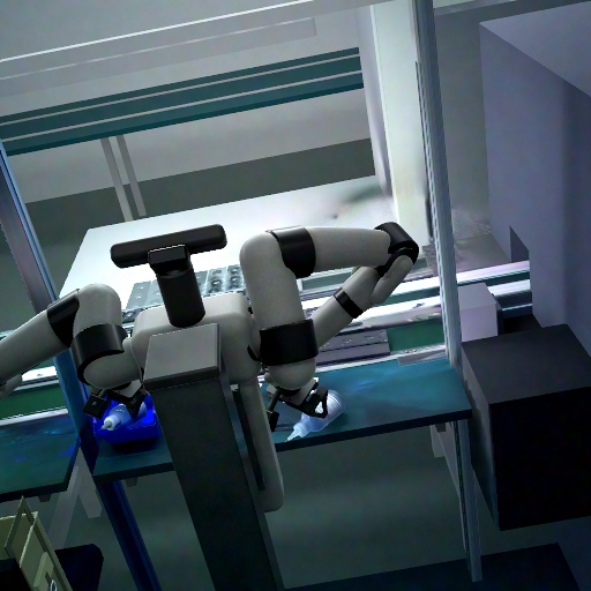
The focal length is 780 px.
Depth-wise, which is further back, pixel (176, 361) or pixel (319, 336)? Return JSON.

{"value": "pixel (319, 336)"}

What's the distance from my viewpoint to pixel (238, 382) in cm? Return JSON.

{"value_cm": 128}

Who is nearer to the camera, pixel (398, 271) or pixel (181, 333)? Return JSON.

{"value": "pixel (181, 333)"}

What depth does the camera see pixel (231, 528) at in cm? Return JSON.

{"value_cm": 124}

